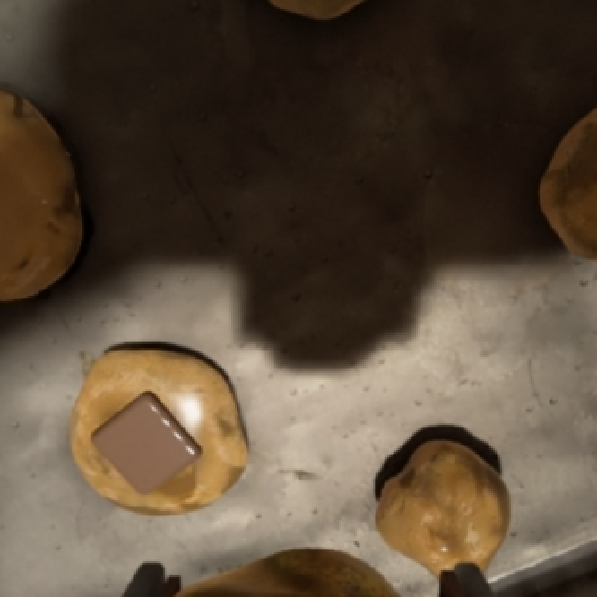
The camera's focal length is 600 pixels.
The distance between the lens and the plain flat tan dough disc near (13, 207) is 18.5 cm.
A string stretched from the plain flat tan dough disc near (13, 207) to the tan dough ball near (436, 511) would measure 15.7 cm.
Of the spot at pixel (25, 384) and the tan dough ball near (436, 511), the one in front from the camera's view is the tan dough ball near (436, 511).
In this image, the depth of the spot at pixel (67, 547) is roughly 21.4 cm.
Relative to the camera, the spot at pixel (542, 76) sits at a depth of 18.4 cm.
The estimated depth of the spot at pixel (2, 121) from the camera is 18.2 cm.
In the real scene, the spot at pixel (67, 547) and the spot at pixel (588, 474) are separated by 19.3 cm, point to point.
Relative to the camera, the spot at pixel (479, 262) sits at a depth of 19.4 cm.
